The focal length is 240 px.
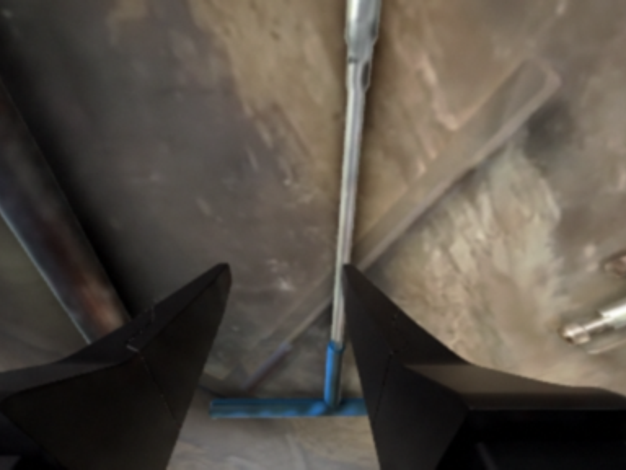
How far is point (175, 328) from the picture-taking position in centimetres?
6.9

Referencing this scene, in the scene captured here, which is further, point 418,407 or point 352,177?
point 352,177

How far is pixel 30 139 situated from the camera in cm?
11.6

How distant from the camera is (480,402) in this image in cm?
3.4

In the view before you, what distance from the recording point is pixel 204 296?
0.083m

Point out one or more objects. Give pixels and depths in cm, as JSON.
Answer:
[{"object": "steel rod", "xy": [357, 38], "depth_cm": 10.1}]

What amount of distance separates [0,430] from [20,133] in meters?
0.140

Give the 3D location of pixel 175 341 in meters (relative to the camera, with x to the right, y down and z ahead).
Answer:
(-0.039, 0.031, 0.069)

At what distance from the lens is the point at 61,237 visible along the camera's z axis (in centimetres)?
12.7

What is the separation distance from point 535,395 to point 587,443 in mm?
13

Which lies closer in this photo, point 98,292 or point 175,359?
point 175,359

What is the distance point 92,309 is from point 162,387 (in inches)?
4.76

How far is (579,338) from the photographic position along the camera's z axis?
6.66 inches

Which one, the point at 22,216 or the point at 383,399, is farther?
the point at 22,216

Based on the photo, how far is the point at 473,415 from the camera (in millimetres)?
34

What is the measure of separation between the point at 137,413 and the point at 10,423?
2.7 cm

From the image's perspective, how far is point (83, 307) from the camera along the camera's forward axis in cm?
14.1

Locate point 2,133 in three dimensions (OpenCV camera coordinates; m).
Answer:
(-0.137, -0.045, 0.105)
